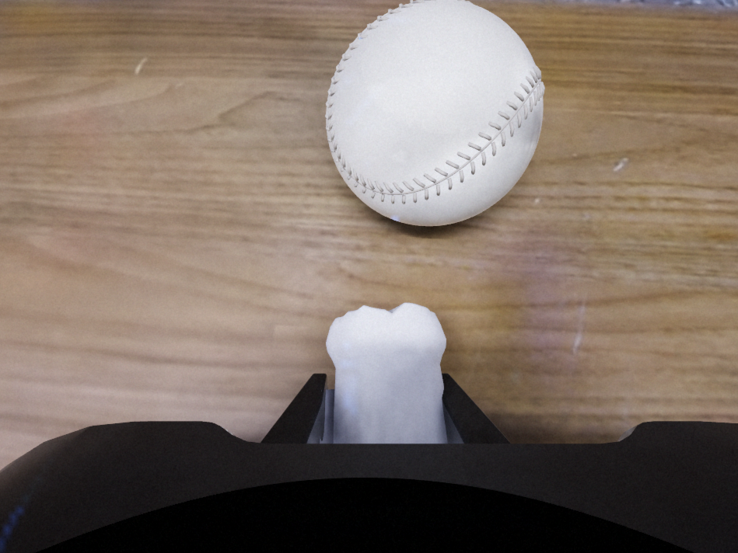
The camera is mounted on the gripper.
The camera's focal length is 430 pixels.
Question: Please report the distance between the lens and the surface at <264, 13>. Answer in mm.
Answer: Approx. 211 mm

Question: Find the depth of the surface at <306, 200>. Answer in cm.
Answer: Approx. 18.1 cm

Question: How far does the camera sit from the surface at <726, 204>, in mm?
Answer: Approx. 183 mm

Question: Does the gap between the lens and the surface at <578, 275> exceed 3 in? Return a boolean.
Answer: True

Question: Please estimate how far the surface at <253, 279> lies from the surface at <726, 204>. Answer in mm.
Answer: Approx. 201 mm

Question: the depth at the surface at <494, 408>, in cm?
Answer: Approx. 15.7 cm

